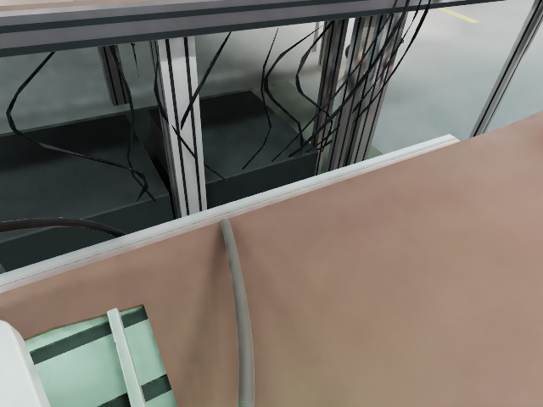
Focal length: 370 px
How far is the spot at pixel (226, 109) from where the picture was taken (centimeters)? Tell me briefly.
Estimated at 144.0 cm.
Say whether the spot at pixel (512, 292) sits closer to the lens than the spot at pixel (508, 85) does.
Yep.
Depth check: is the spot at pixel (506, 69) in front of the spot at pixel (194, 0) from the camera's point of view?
Nope.
